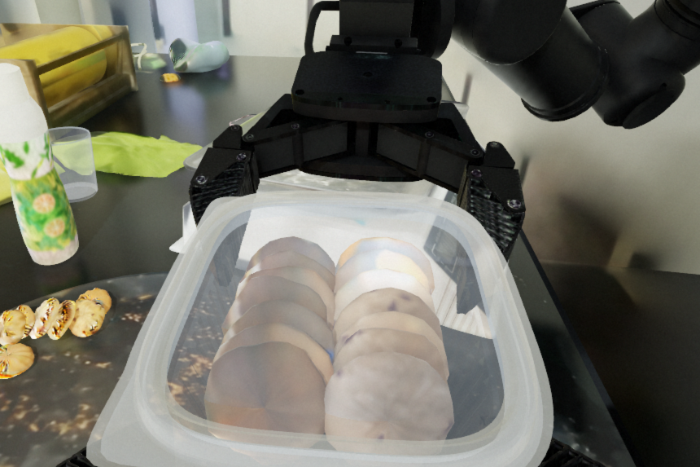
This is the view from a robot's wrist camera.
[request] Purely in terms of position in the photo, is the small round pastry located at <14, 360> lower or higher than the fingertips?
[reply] Higher.
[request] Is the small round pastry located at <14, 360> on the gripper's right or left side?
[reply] Left.
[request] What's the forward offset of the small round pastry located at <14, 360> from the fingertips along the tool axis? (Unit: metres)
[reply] 0.239 metres.
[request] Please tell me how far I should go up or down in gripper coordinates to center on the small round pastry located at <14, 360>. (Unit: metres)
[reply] Down: 0.086 metres.
